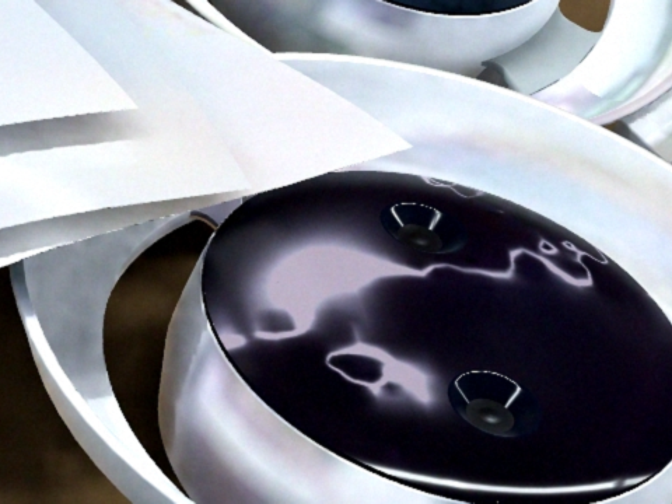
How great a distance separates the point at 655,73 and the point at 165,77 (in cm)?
14.3

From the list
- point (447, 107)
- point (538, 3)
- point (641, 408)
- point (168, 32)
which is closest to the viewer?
point (641, 408)

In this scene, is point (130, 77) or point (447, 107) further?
point (447, 107)

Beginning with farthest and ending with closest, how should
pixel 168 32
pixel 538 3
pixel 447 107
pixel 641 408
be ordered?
pixel 538 3 → pixel 447 107 → pixel 168 32 → pixel 641 408

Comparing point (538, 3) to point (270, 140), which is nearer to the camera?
point (270, 140)

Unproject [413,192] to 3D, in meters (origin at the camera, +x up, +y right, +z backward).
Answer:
(0.010, 0.013, -0.440)

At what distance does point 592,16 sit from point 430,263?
0.567 ft

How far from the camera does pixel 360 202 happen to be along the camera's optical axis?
1.418ft

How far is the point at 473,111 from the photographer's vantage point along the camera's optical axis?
47.4 cm

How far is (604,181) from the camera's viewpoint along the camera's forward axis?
0.47 metres

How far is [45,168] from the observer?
385mm

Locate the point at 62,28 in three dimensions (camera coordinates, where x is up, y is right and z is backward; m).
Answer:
(0.037, -0.045, -0.415)

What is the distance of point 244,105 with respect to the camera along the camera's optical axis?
16.51 inches

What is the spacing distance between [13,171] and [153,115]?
2.9cm

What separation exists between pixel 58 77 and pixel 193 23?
2.23 inches

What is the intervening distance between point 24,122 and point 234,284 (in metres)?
0.04

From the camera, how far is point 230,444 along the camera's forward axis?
394mm

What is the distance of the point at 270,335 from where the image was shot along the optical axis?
39.7 cm

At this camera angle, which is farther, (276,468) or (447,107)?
(447,107)

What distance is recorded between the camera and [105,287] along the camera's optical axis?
421 millimetres

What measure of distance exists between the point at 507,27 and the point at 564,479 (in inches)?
5.74

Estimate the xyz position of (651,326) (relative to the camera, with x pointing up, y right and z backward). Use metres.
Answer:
(-0.013, 0.053, -0.427)

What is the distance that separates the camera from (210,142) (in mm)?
397
